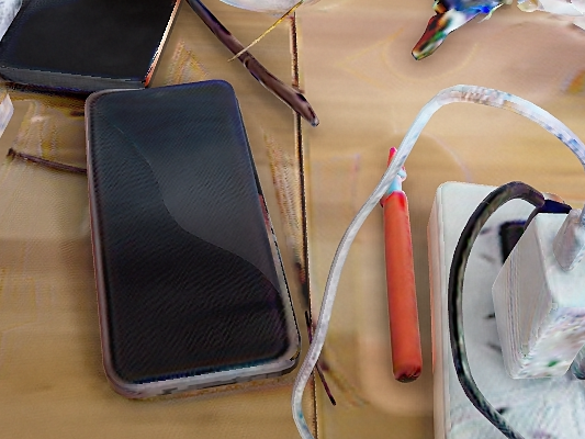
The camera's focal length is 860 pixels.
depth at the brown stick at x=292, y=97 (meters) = 0.428
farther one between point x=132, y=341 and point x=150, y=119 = point x=150, y=119
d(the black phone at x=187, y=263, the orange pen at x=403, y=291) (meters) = 0.094
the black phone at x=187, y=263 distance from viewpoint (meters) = 0.371
